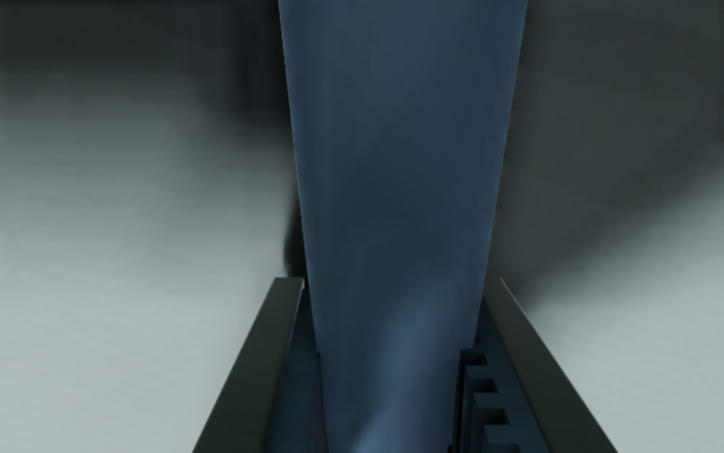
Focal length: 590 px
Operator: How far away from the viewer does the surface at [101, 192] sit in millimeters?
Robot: 66
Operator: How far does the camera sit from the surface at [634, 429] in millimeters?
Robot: 97
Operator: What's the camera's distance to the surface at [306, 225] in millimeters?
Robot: 48
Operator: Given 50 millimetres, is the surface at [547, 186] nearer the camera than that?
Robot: no
